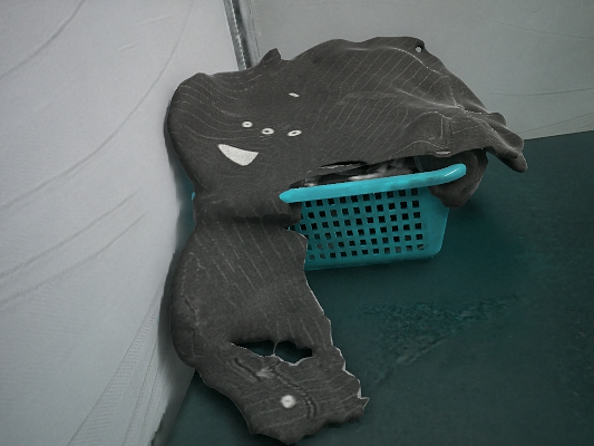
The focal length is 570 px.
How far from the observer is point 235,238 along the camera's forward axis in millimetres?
509

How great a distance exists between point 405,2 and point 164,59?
0.372 metres

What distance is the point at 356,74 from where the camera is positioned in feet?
2.089

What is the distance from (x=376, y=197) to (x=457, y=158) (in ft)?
0.258

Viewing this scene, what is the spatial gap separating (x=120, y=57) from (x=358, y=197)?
0.759ft

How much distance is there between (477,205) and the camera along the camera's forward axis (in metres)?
0.631

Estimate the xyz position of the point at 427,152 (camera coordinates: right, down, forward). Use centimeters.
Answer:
(11.1, -6.0, 48.0)

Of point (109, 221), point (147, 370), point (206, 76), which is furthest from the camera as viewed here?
point (206, 76)

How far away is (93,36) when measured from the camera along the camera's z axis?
42.1 centimetres

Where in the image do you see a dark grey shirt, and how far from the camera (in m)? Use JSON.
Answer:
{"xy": [256, 260], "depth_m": 0.510}

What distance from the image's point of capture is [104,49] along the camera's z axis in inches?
17.14

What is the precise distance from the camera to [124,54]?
467 millimetres

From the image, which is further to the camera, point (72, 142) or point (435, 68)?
point (435, 68)

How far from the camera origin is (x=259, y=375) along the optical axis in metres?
0.436

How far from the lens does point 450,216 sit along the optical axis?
2.037 feet

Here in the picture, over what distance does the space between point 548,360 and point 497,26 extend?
51.3 centimetres

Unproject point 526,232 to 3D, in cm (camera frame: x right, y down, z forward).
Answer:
(22.9, 0.9, 56.4)

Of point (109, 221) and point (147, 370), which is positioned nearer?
point (109, 221)

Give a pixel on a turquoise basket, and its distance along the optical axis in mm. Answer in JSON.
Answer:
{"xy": [432, 231], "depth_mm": 523}
